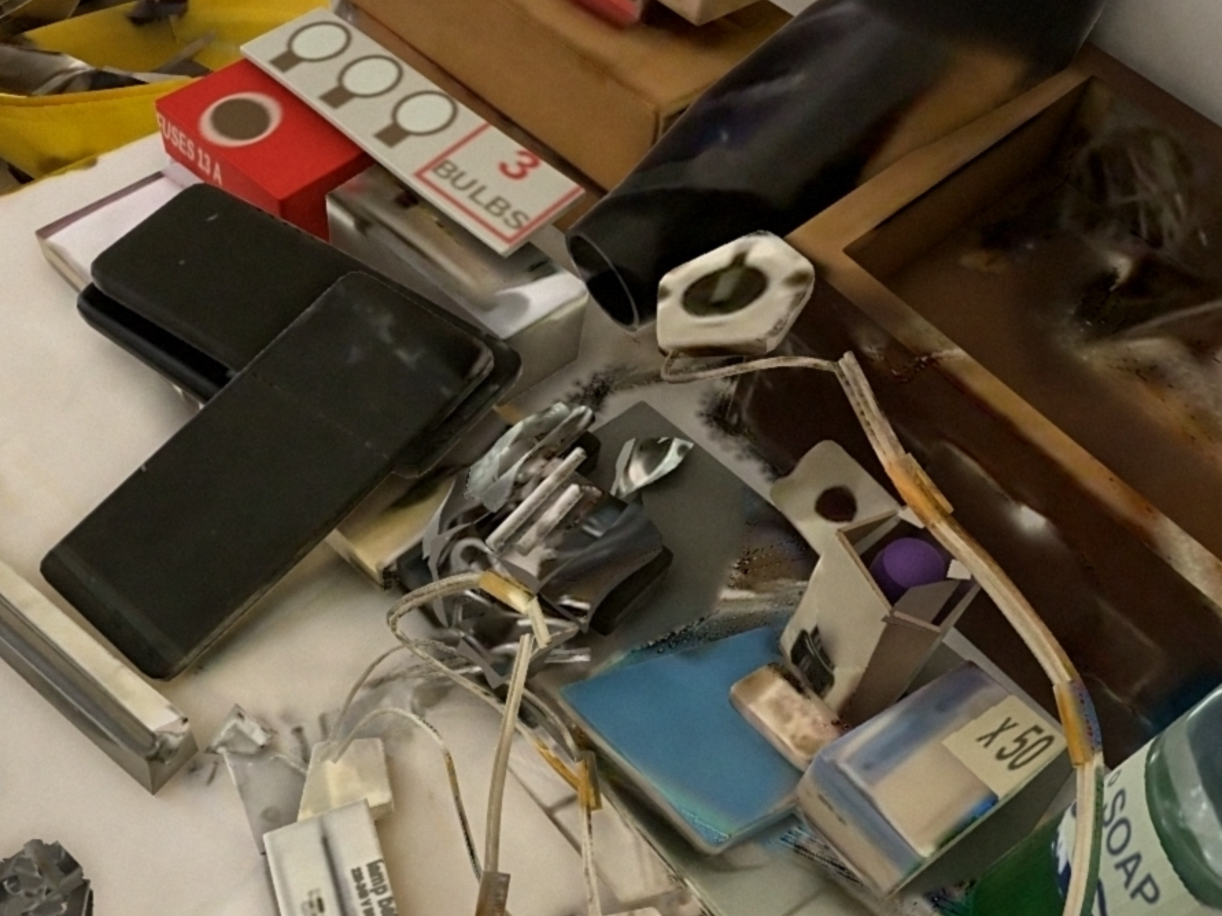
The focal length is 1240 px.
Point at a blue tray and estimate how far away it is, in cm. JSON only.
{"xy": [683, 737], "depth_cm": 41.8}
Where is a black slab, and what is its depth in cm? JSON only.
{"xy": [253, 516], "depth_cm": 44.4}
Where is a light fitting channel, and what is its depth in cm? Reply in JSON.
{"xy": [8, 620], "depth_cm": 42.7}
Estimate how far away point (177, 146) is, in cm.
53.8
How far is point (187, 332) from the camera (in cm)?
47.1
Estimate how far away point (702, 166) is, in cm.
44.9
